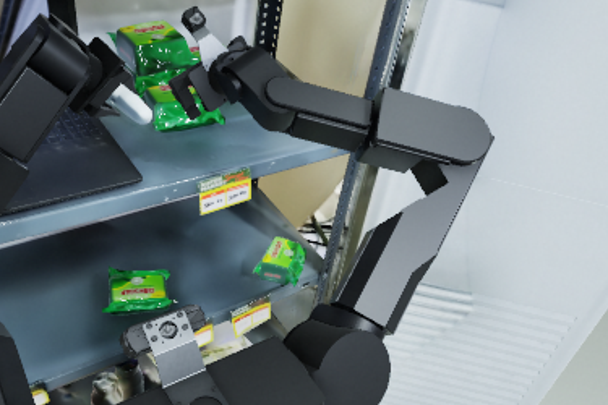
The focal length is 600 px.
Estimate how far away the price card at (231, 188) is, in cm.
110.9
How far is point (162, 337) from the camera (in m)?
0.671
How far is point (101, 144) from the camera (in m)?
1.001
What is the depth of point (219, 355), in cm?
157.4
